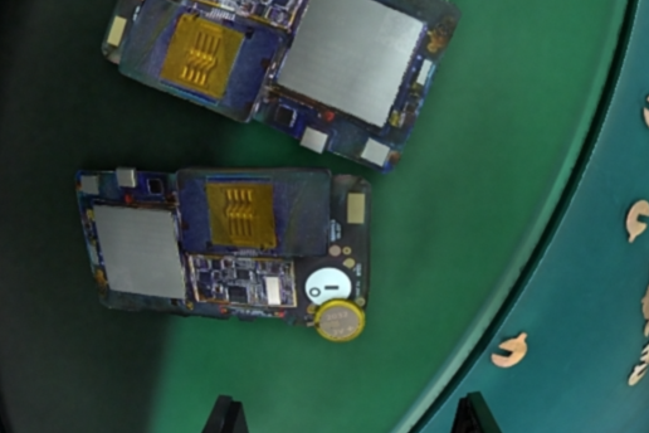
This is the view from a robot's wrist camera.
Question: gripper axis vs the dark circuit board @ x=322, y=233: inside 2 cm? (yes/no)
Answer: no

Question: How much reach is still needed along the approach axis to get level with the dark circuit board @ x=322, y=233?
Answer: Something like 5.4 cm.

Question: Sighting down the gripper, is the surface at x=250, y=103 within 4 cm of that line? (yes/no)
Answer: no

Question: How far away along the pointing direction is the yellow rimmed round module @ x=346, y=325 from the gripper fingertips?
Answer: 5.5 cm in the pointing direction.

Question: For the surface at x=405, y=193, what's the left/right correction for the gripper?
Answer: My estimate is 2.3 cm to the right.

